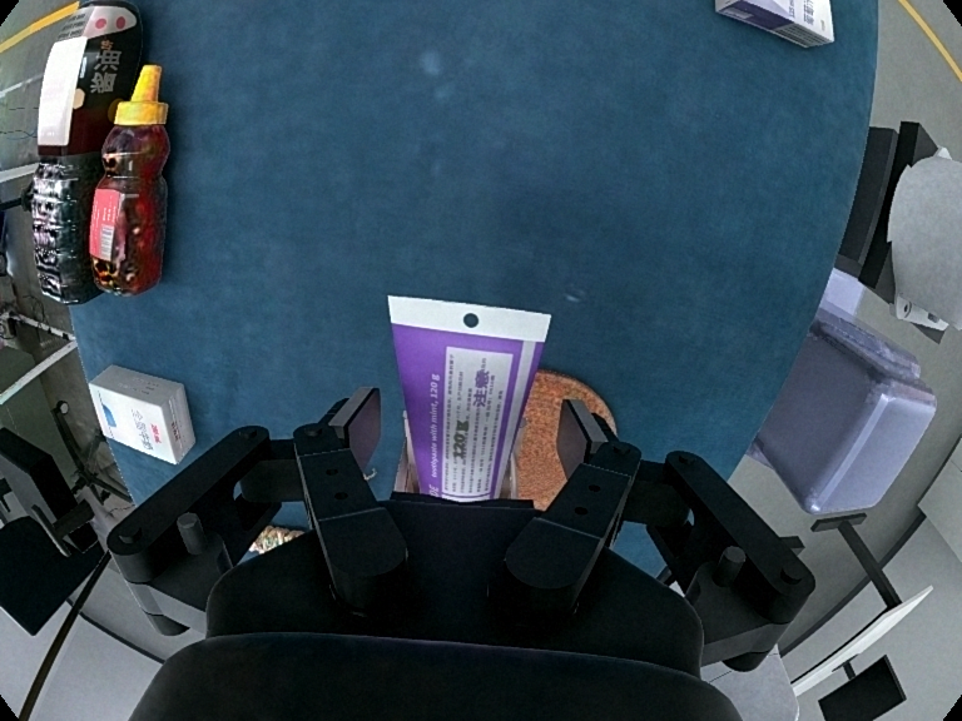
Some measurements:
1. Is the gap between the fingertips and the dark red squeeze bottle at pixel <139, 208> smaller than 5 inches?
no
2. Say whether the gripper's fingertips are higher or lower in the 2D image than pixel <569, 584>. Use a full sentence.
The gripper's fingertips are higher in the 2D image.
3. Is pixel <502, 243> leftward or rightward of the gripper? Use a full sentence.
The lateral correction needed for pixel <502, 243> is to the right.
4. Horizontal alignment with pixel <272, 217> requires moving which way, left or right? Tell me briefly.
Relative to my fingers, pixel <272, 217> is on my left.
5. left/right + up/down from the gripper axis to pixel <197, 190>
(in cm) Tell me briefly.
Move 19.9 centimetres left and 11.7 centimetres up.
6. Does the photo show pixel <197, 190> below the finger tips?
No.
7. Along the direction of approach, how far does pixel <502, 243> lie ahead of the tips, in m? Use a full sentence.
Along the gripper's pointing direction, pixel <502, 243> lies ahead of the fingertips by 0.119 metres.
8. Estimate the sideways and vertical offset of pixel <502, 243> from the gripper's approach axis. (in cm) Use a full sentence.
It's 1.7 centimetres right and 6.5 centimetres up in the gripper's frame.
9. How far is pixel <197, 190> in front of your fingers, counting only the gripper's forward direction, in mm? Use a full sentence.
For the fingertips to be even with pixel <197, 190>, the arm must advance 106 millimetres.
